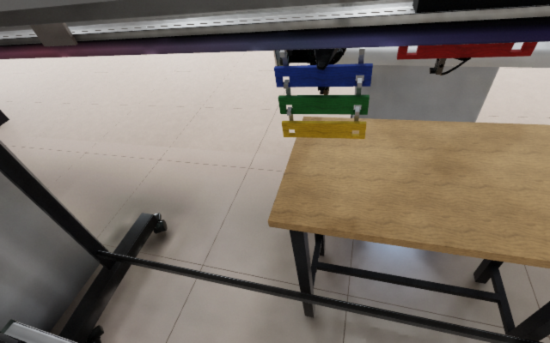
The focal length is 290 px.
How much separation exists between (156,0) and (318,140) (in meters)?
0.471

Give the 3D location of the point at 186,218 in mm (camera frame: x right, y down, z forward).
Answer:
(-436, 232, 1419)

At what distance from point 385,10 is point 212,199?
1.290 meters

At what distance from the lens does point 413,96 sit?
974 mm

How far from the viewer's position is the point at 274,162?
162.5cm

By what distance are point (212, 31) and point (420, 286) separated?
3.089ft

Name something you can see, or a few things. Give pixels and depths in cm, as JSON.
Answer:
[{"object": "desk", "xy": [480, 199], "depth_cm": 52.7}, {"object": "blue slat", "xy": [333, 76], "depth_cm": 47.6}, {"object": "yellow slat", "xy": [319, 129], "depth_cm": 55.7}, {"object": "green slat", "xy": [347, 103], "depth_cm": 50.5}]

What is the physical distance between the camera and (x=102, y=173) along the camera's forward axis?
1771 mm

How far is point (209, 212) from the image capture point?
142.7cm

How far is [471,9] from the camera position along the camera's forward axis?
281 millimetres

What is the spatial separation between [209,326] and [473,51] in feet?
3.599

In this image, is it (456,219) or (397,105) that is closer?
(456,219)

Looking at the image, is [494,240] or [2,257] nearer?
[494,240]

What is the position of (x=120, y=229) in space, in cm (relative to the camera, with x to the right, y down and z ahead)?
(-76.7, 28.8, 142.7)

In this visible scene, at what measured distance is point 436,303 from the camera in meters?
0.987

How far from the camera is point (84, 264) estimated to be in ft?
4.013

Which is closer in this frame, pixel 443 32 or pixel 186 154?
pixel 443 32

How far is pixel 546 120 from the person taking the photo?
156.4 cm
